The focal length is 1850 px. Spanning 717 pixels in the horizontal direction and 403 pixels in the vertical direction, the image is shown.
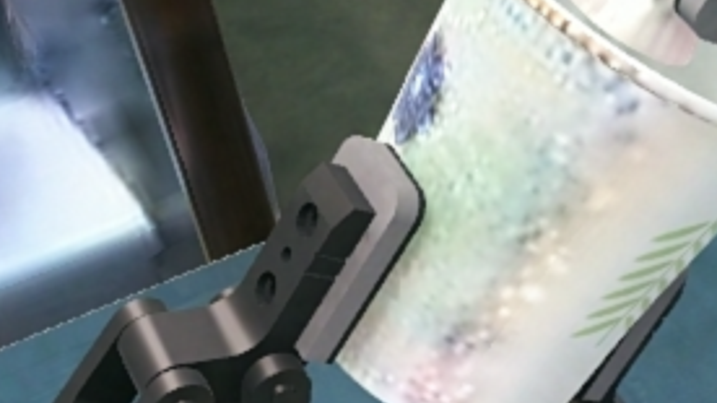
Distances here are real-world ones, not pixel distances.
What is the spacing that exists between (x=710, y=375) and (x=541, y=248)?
47.9cm

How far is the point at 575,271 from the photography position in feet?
1.056

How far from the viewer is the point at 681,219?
31.9 cm

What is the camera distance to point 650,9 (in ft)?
1.031

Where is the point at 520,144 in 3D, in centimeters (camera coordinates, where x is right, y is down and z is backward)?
(2.7, -1.0, -31.2)

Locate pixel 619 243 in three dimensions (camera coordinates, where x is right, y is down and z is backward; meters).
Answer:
(0.045, 0.007, -0.319)

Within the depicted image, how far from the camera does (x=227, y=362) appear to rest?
1.089ft

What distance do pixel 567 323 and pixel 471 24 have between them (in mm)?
57

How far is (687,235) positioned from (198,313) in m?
0.090

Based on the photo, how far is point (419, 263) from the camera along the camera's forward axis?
0.329 m

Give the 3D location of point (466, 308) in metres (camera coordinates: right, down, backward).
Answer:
(0.019, 0.019, -0.328)

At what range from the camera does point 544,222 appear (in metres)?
0.316

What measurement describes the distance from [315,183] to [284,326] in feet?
0.087

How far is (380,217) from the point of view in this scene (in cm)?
32.3

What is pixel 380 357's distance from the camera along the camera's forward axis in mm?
339

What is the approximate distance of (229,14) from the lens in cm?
219.9

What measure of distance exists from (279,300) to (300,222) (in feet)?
0.047
